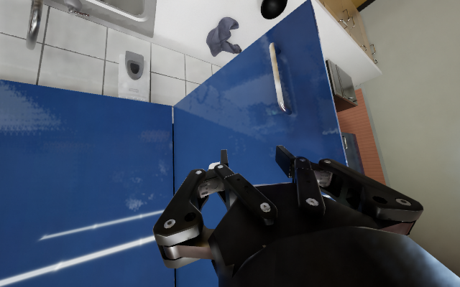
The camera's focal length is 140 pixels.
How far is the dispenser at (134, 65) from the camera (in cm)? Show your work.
True size ≈ 14.2 cm
Opposite edges: (134, 52), (134, 80)
Size in pixels = 80 − 52 = 28 px
Distance = focal length × true size ÷ size in pixels = 140 × 14.2 ÷ 28 = 71.0 cm
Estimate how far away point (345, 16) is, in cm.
114.3
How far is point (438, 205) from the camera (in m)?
1.134
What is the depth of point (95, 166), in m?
0.351
